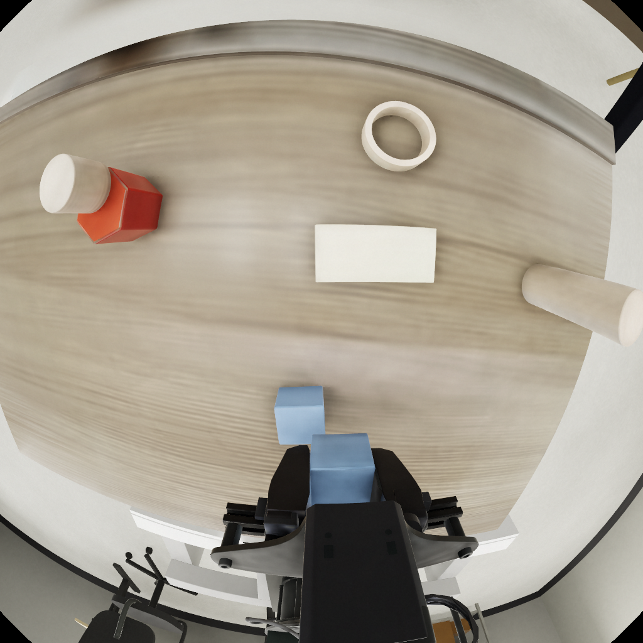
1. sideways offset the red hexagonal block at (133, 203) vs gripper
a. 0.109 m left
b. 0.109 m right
a
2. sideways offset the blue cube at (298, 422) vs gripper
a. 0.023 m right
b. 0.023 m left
b
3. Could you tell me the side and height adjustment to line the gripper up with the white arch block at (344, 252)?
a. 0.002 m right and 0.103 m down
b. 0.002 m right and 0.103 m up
b
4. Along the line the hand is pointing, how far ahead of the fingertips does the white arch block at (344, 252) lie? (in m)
0.025 m
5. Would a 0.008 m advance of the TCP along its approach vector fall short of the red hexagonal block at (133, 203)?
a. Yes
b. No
a
